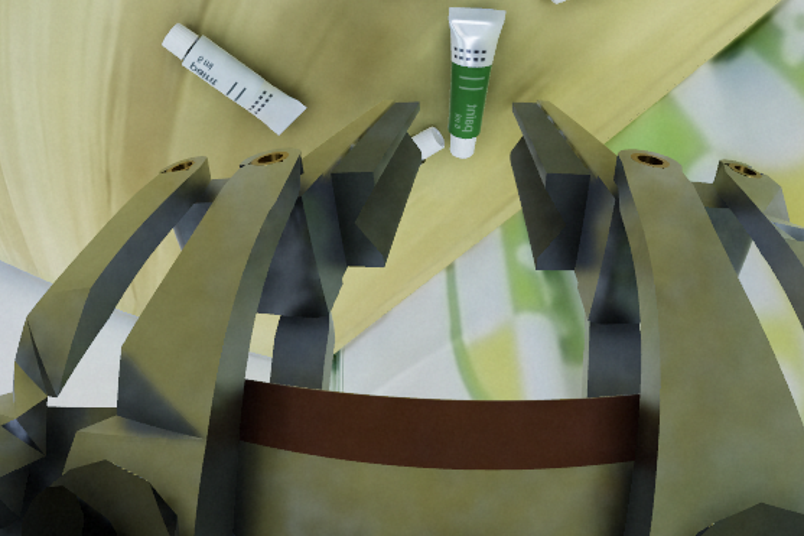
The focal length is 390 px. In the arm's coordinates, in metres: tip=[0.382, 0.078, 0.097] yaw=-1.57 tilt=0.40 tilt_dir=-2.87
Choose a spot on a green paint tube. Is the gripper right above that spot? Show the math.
Green paint tube: pixel (468, 35)
Spot straight below the gripper: (458, 86)
Offset right in the picture: about 0.004 m
Offset up in the picture: about 0.019 m
Picture right, in the arm's axes = (cos(yaw), sin(yaw)) = (cos(-1.57), sin(-1.57)) = (0.001, -1.000)
Picture up, in the arm's axes = (-sin(yaw), cos(yaw)) = (1.000, 0.001)
Move = offset right * picture right + offset up * picture up = 0.004 * (0.001, -1.000) + 0.019 * (1.000, 0.001) = (0.019, -0.004) m
New position = tip + move = (0.382, 0.078) + (0.019, -0.004) = (0.401, 0.074) m
Length of the move = sqrt(0.019^2 + (-0.004)^2) = 0.019 m
Lined up (within 0.02 m)? 0.019 < 0.02, so yes
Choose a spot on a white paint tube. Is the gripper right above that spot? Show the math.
White paint tube: pixel (223, 62)
Spot straight below the gripper: (458, 86)
Offset right in the picture: about -0.086 m
Offset up in the picture: about 0.024 m
Picture right, in the arm's axes = (cos(yaw), sin(yaw)) = (cos(-1.57), sin(-1.57)) = (0.001, -1.000)
Picture up, in the arm's axes = (-sin(yaw), cos(yaw)) = (1.000, 0.001)
Move = offset right * picture right + offset up * picture up = -0.086 * (0.001, -1.000) + 0.024 * (1.000, 0.001) = (0.024, 0.086) m
New position = tip + move = (0.382, 0.078) + (0.024, 0.086) = (0.406, 0.164) m
Length of the move = sqrt(0.024^2 + 0.086^2) = 0.089 m
Lined up (within 0.02 m)? 0.089 >= 0.02, so no
